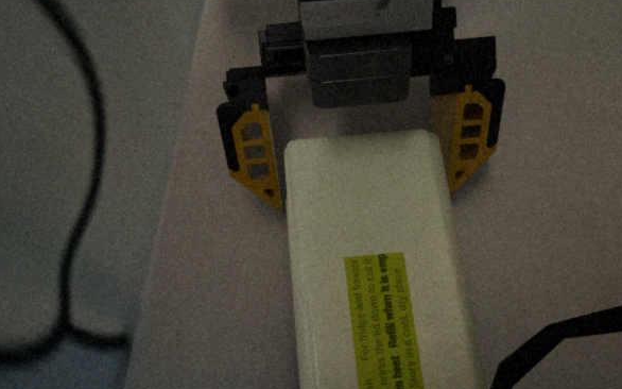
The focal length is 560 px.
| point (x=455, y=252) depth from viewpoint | 272 mm. |
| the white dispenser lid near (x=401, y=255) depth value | 260 mm. |
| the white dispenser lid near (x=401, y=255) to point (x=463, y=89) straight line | 96 mm. |
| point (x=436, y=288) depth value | 255 mm. |
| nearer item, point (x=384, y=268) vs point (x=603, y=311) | Point (x=603, y=311). |
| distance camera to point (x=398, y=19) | 225 mm. |
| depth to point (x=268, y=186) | 311 mm. |
